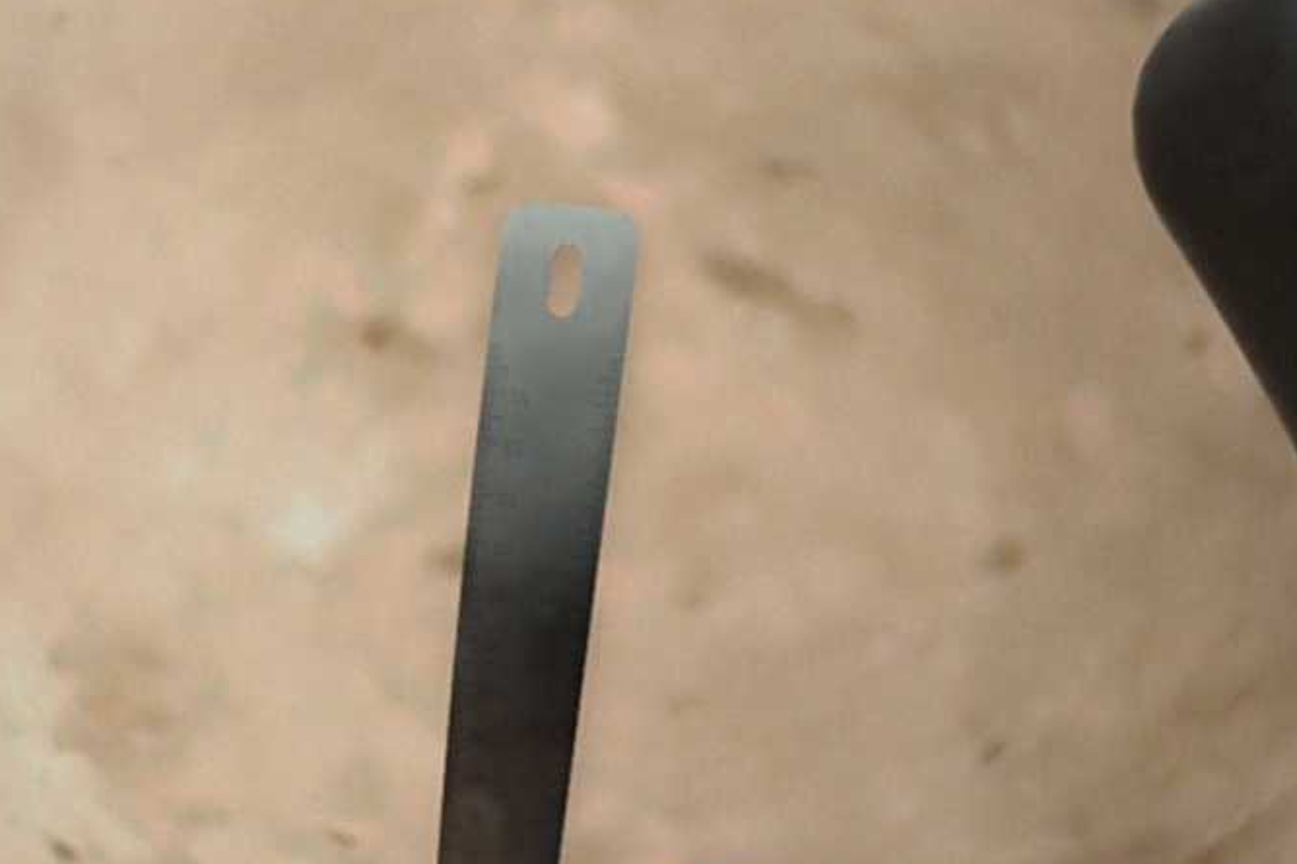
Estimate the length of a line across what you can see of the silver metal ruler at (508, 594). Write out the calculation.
Real size ≈ 2.8 cm
Edges: (460, 588), (593, 605)
Size in the image = sqrt((593 - 460)^2 + (605 - 588)^2) = 134 px
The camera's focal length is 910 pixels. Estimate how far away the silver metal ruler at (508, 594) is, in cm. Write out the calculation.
Depth = focal length * real size / size in the image = 910 * 2.8 / 134 = 19.0 cm
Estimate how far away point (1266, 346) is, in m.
0.113
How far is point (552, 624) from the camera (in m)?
0.185
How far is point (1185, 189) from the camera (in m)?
0.110
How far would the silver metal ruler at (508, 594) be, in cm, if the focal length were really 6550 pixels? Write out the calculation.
Depth = focal length * real size / size in the image = 6550 * 2.8 / 134 = 136.9 cm
